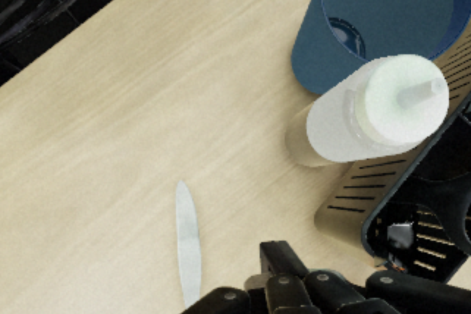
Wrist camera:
delta to the black utensil at <462, 188> (gripper frame)	0.13 metres to the right, then 0.02 metres up, then 0.06 metres forward
gripper advance needed to reach the squeeze bottle at <327, 115>	0.06 metres
planar fingertip move to the squeeze bottle at <327, 115>	0.04 metres to the right, then 0.06 metres up
the silver utensil at <194, 263> left/right from fingers	0.03 metres to the left
lateral gap from the jaws to the spot at <292, 106>	0.06 metres to the right
